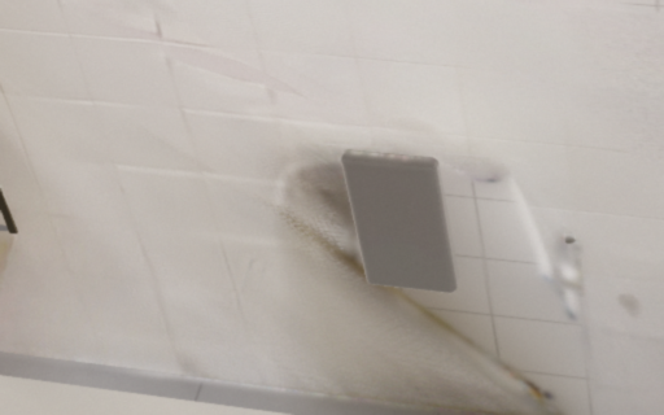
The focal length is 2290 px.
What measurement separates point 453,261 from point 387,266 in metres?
0.119

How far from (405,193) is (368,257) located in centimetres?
19.9

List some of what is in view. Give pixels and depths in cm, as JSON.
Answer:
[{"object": "grey rectangular slab", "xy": [403, 234], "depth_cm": 388.2}]

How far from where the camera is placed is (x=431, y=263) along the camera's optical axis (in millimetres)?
3925

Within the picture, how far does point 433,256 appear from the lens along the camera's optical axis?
153.80 inches

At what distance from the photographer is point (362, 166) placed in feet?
12.385

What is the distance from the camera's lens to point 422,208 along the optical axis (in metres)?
3.817

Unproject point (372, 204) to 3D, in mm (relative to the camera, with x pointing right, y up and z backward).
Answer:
(68, 5, -3843)

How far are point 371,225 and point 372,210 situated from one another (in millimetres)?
39

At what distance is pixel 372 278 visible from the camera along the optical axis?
157.43 inches

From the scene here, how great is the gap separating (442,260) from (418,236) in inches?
2.62

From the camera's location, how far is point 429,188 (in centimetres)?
377.3

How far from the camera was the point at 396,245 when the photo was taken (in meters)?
3.912

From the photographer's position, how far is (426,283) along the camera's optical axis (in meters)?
3.970

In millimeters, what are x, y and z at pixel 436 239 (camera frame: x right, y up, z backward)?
(176, -54, -3870)
